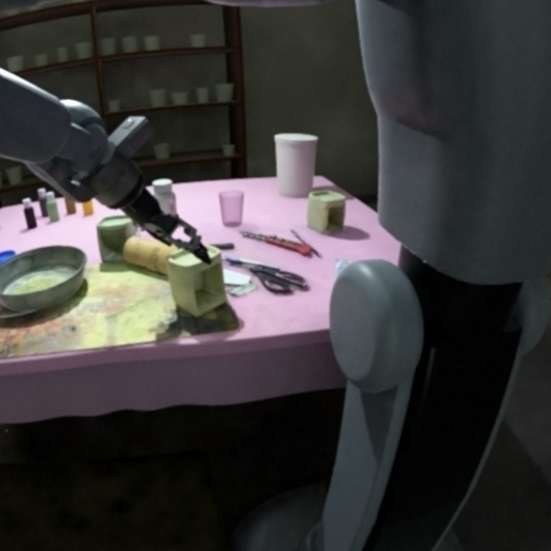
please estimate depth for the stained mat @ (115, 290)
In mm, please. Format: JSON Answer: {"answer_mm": 733}
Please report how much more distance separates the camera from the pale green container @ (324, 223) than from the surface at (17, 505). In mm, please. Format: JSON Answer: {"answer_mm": 453}
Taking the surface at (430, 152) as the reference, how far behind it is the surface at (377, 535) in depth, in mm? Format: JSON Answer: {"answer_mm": 145}
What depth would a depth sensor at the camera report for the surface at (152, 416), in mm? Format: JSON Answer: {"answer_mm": 1320}
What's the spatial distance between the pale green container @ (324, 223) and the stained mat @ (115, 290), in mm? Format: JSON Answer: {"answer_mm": 537}
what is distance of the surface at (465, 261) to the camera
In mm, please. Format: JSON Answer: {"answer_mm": 327}
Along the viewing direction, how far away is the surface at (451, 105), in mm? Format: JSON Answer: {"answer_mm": 272}
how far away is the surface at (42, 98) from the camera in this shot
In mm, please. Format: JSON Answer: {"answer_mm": 290}
